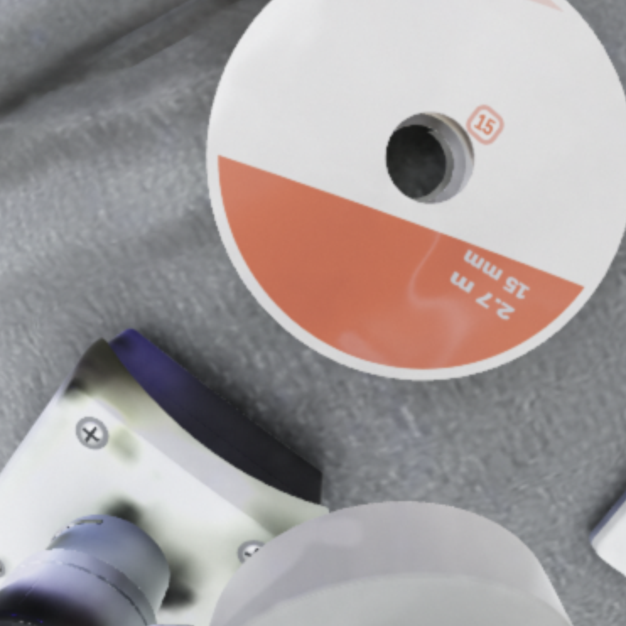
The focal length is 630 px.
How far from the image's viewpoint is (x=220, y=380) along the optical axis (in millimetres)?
196

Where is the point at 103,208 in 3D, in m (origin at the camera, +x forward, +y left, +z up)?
(0.182, 0.063, 0.031)

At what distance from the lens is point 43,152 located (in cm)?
17.9

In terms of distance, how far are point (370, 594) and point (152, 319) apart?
14.0 cm

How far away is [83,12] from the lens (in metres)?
0.154

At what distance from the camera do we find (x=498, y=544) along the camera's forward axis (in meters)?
0.079

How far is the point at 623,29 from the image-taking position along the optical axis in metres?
0.170

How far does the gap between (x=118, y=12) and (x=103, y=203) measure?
0.058 m

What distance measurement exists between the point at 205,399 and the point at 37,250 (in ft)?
0.230

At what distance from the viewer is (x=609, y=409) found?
0.192 meters

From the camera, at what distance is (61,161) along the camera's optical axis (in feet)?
0.593

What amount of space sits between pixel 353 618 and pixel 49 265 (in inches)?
6.11

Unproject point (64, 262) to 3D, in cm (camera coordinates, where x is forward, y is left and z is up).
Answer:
(18.7, 7.7, 1.5)

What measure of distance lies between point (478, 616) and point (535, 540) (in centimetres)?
15.3

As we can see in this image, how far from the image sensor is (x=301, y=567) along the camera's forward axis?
7.5 centimetres

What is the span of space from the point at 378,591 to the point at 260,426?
132mm

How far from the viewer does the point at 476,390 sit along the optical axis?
0.636 feet

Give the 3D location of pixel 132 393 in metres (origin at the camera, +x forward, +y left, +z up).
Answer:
(0.154, 0.045, -0.021)
